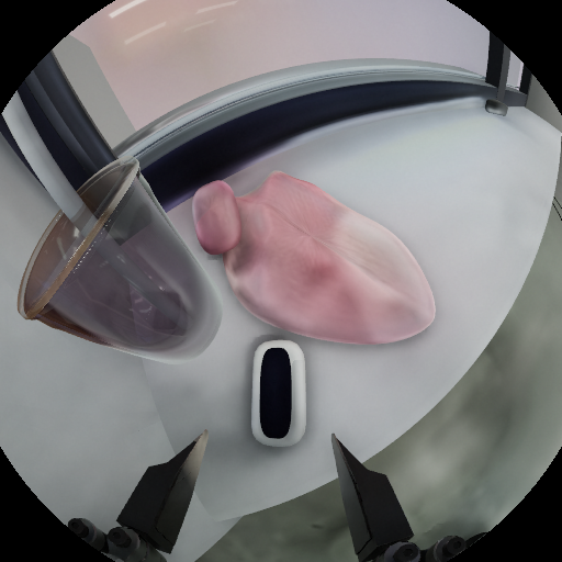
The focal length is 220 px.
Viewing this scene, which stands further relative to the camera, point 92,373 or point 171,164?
point 171,164

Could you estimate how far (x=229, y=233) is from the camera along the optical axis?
0.544ft

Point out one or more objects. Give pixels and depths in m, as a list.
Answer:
- clear container (124, 267): 0.072 m
- white straw (52, 179): 0.055 m

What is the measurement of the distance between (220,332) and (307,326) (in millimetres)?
66

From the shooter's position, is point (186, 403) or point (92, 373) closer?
point (92, 373)

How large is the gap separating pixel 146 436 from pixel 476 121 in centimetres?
70.2

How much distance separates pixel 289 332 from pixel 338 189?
148 mm

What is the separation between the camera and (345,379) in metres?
0.124

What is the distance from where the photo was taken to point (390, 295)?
123mm

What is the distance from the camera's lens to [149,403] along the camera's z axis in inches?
5.20

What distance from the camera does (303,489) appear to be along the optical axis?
0.094 metres

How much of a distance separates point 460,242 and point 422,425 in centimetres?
46.2

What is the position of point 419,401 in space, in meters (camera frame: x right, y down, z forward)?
(0.084, 0.073, 0.105)

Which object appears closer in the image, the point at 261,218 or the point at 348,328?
the point at 348,328

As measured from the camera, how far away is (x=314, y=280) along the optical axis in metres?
0.145

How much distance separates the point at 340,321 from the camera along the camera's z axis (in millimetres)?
129

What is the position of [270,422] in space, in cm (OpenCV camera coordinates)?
(-0.6, 7.5, 10.3)

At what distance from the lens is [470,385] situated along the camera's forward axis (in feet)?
1.235
